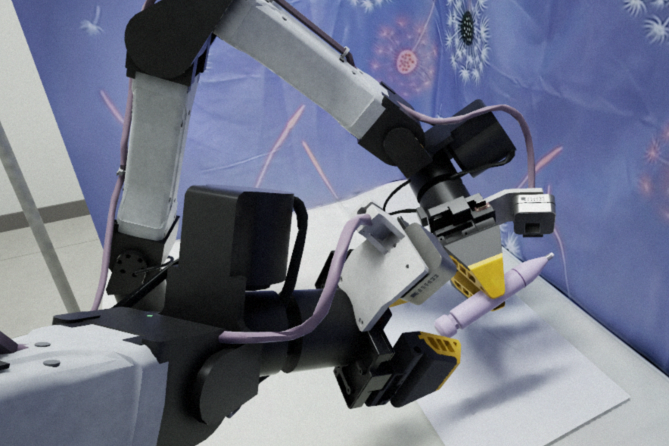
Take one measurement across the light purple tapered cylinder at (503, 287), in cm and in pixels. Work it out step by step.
Real size ≈ 12.4 cm
Opposite edges: (453, 322), (553, 253)
Size in the image = sqrt((553 - 453)^2 + (322 - 253)^2) = 121 px
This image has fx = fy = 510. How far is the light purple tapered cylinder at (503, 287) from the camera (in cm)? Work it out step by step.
Depth = focal length * real size / size in the image = 510 * 12.4 / 121 = 52.3 cm
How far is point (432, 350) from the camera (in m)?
0.363
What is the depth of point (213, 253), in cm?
29.4
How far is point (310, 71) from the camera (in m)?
0.514
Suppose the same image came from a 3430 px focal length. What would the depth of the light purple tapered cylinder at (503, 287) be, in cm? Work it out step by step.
Depth = focal length * real size / size in the image = 3430 * 12.4 / 121 = 351.5 cm
